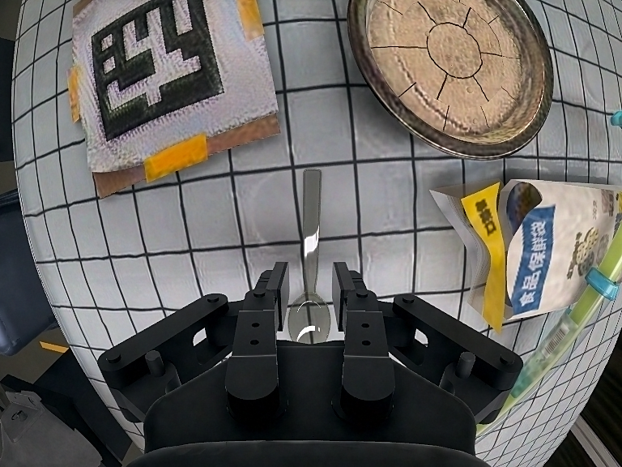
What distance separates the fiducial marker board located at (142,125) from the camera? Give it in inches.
Around 6.2 inches.
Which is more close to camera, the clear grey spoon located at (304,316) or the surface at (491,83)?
The surface at (491,83), by the look of it.
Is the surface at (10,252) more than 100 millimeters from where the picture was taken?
Yes
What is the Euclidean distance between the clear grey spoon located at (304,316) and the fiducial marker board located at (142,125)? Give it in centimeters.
About 17.2 centimeters apart.
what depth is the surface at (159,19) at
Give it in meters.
Close to 0.136 meters.
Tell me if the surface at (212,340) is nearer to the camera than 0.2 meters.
Yes
